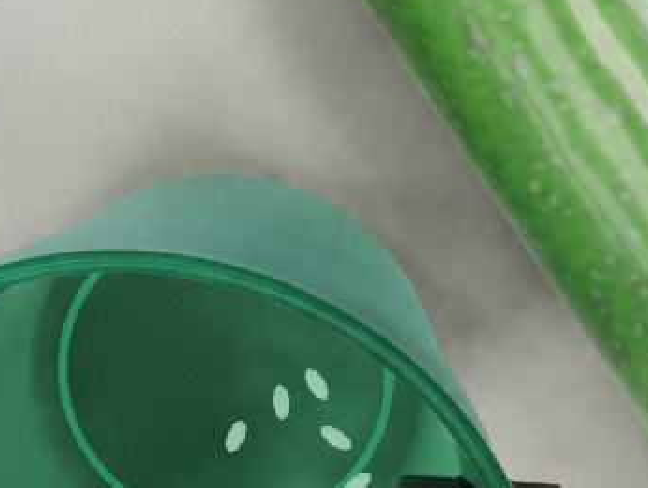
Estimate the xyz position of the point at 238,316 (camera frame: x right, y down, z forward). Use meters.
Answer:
(-0.012, 0.010, 0.220)

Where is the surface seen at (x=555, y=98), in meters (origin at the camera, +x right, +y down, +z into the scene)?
(0.026, -0.016, 0.182)

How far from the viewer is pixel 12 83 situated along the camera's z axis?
223 mm

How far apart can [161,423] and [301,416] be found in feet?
0.066

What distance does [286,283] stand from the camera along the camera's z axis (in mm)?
136

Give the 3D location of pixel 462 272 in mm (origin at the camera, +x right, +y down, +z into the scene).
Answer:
(20, 4, 228)

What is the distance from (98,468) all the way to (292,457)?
0.028 meters

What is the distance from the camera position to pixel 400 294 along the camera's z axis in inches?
7.36

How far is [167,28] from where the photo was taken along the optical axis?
221 mm

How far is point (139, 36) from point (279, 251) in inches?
3.09

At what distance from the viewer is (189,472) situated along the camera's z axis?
22.6 centimetres

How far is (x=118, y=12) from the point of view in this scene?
220mm

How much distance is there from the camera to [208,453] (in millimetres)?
225

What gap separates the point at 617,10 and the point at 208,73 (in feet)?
0.214

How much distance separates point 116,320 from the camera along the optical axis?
0.221 metres

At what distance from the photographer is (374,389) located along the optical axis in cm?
22.2
